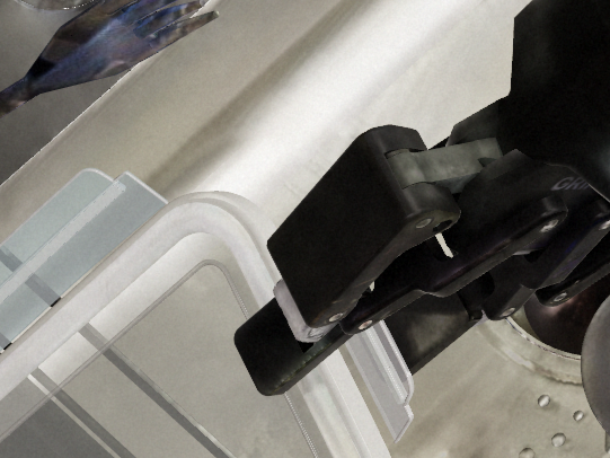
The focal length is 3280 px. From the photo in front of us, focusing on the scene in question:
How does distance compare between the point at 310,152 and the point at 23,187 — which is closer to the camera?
the point at 23,187

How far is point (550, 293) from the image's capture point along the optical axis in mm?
933

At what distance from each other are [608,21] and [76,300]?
24.7cm

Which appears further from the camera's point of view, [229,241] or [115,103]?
[115,103]

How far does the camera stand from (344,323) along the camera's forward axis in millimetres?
876

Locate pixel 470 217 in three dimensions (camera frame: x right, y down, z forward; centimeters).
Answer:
(4.3, -0.3, 85.5)

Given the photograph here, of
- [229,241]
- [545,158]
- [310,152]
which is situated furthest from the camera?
[310,152]

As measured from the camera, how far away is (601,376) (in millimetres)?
1141

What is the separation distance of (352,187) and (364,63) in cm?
51.8

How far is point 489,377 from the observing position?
128.9 centimetres

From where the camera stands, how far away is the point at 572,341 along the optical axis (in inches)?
52.65

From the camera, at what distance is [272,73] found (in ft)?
4.346

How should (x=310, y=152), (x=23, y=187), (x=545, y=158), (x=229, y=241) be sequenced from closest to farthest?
(x=545, y=158) → (x=229, y=241) → (x=23, y=187) → (x=310, y=152)

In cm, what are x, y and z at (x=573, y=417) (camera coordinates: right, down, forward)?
(10.5, 7.4, 127.9)

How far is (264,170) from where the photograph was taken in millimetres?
1328

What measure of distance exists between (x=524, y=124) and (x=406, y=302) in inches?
2.72

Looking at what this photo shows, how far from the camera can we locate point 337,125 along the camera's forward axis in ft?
4.392

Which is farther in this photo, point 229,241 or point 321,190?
point 229,241

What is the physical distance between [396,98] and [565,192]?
1.587 feet

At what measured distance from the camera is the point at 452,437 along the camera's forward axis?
1275mm

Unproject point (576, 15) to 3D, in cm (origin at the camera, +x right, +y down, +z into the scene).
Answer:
(6.9, -5.4, 82.8)

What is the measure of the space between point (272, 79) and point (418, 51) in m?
0.068

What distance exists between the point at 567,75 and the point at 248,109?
50.5cm
